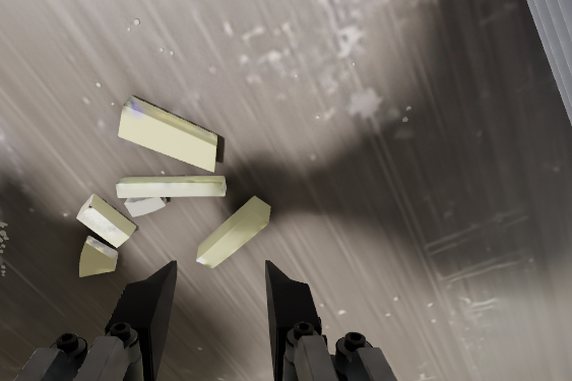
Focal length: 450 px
Is the pale yellow chunk near (107, 257) found on the right side of the jaws from the camera's view? True or false?
false
Is the spot at (173, 126) found on the right side of the jaws from the camera's view? True or false?
false
Is the spot at (79, 274) found on the right side of the jaws from the camera's view? True or false?
false
What is the depth value of the pale yellow chunk near (107, 257)?
about 0.260m
how far forward must the claw go to be level with the spot at (79, 274)
about 0.071m
0.02m forward along the gripper axis — would that still leave it short of the spot at (173, 126)? True or false?
true
